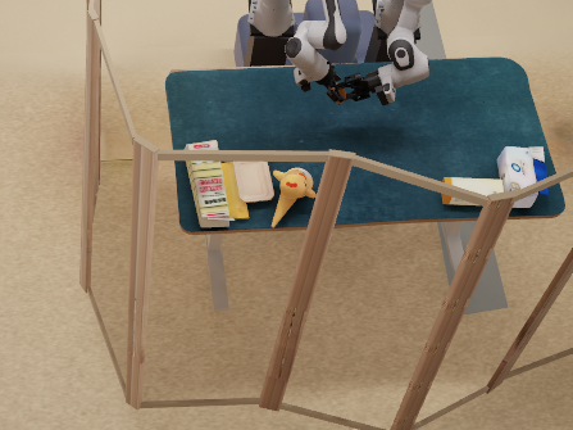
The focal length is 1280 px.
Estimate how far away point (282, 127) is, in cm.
471.9
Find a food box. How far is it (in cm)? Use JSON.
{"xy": [262, 188], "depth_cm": 452.0}
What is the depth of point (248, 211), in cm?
449.3
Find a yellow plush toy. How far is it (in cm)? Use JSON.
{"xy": [294, 180], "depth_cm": 441.2}
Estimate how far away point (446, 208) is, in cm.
457.9
